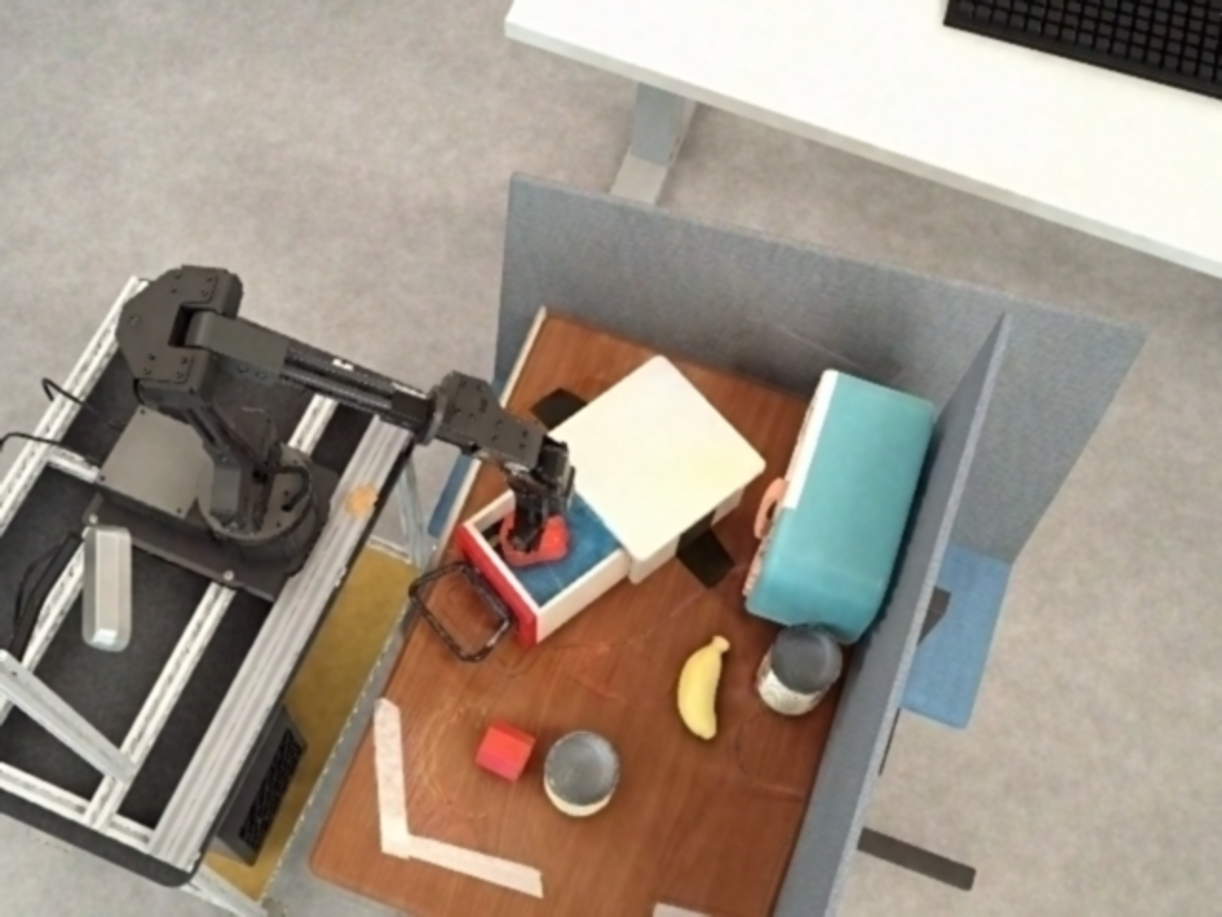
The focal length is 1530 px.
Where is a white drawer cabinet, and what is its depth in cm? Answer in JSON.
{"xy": [650, 484], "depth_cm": 139.6}
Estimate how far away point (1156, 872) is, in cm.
205.4
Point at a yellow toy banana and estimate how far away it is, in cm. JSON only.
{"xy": [701, 702], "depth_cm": 139.7}
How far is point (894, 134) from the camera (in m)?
1.621
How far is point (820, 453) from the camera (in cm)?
136.3
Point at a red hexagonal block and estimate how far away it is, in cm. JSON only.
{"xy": [512, 746], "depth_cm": 136.3}
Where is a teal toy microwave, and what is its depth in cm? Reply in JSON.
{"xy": [831, 560], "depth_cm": 132.7}
